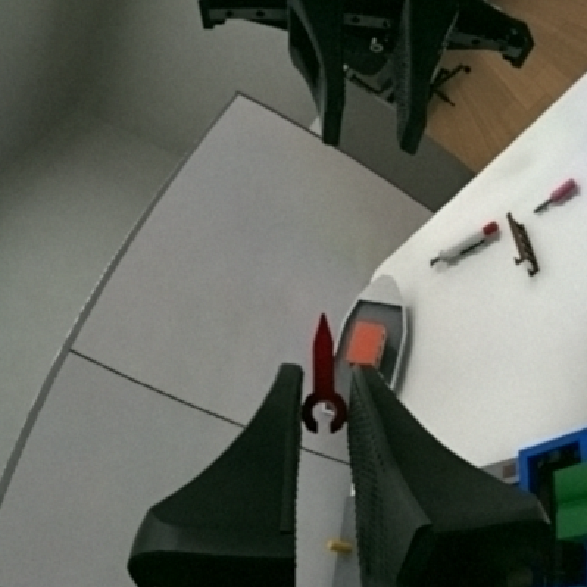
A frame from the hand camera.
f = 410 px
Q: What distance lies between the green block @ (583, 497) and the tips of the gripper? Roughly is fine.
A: About 8 in
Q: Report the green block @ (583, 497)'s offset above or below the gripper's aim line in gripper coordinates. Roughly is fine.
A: 4 in down
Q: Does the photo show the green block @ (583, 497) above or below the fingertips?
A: Below
